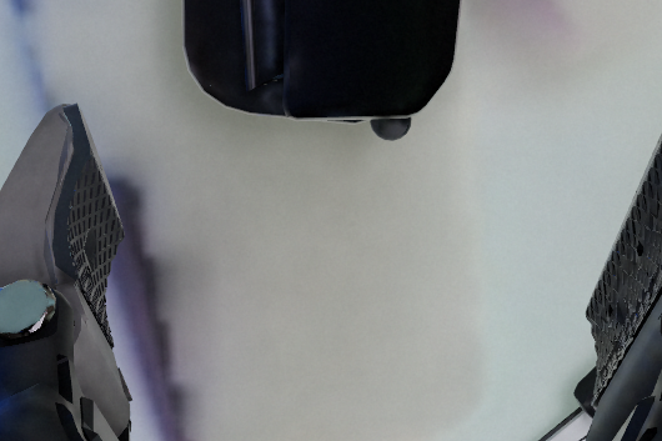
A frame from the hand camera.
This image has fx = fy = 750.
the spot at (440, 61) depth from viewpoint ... 16.4 cm
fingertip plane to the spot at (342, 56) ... 2.6 cm
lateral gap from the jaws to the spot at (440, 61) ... right 1.4 cm
